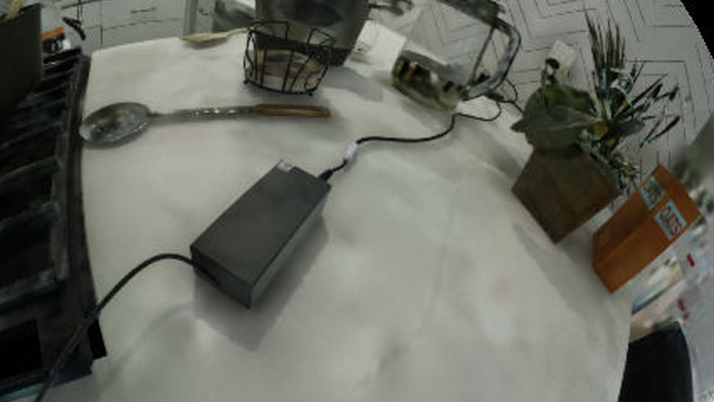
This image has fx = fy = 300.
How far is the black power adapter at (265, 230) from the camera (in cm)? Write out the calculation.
Actual size ≈ 5.1 cm
Edge pixels: (230, 205), (292, 250)
Apparent size = sqrt((292 - 230)^2 + (250 - 205)^2) = 77 px
Distance = focal length * actual size / apparent size = 300 * 5.1 / 77 = 19.9 cm
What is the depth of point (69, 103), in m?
0.24
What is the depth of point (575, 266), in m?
0.33
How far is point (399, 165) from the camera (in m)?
0.34
